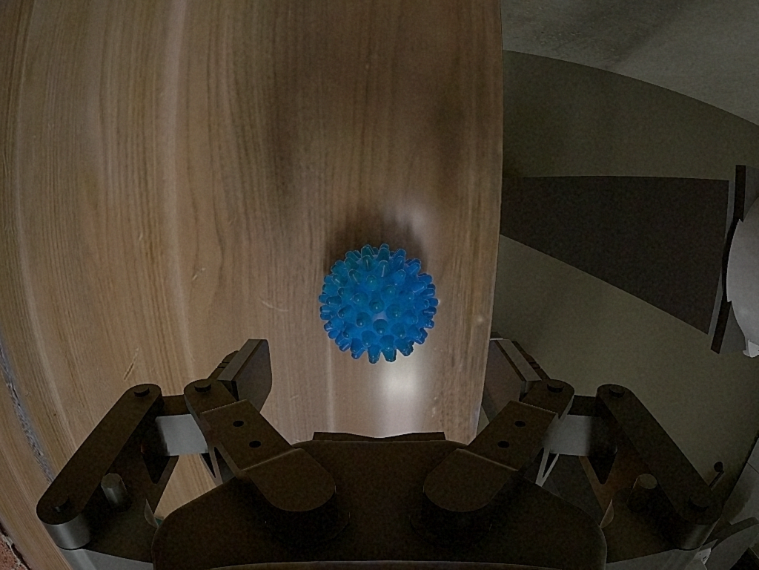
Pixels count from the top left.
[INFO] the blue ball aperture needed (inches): 2.4
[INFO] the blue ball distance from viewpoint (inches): 7.8
